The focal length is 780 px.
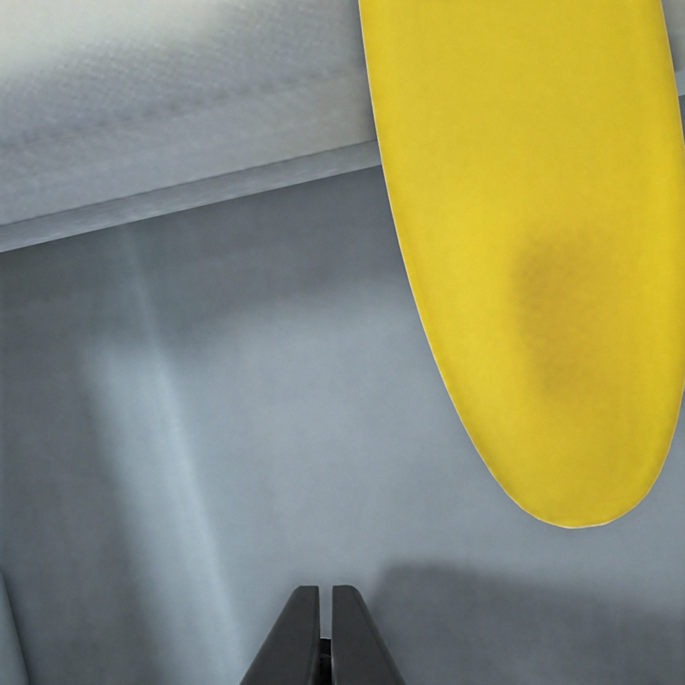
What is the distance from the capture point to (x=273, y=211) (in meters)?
0.123

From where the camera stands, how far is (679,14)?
0.072 m

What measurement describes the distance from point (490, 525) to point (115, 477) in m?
0.059

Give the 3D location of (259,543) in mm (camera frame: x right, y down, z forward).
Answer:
(-13, 31, 121)

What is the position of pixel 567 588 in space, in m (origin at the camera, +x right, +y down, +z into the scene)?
(0.035, 0.038, 0.122)

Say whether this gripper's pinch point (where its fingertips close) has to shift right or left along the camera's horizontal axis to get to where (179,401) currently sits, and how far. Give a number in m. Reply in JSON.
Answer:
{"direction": "left", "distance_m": 0.023}

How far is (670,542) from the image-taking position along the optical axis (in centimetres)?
12.2

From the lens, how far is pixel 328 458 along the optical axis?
4.80 inches

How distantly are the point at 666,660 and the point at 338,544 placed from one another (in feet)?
0.177

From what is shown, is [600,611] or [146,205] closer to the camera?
[146,205]

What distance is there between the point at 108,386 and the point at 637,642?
9.1cm

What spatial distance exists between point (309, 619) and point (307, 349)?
0.145 feet

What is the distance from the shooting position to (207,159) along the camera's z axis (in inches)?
2.70

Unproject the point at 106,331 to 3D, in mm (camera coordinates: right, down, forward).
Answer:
(-37, -2, 122)

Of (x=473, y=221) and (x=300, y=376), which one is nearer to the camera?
(x=473, y=221)

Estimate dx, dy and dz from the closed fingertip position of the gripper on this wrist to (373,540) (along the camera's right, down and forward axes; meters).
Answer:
(0.007, -0.007, 0.016)

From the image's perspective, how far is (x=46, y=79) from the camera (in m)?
0.072

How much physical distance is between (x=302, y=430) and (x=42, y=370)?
0.136ft

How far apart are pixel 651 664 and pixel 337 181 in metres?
0.090

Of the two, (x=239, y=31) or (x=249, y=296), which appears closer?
(x=239, y=31)

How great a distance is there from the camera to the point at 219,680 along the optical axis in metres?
0.121

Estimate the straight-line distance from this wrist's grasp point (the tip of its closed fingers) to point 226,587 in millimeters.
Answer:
22

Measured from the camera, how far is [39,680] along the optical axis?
12.0 centimetres

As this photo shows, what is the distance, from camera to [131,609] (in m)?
0.121
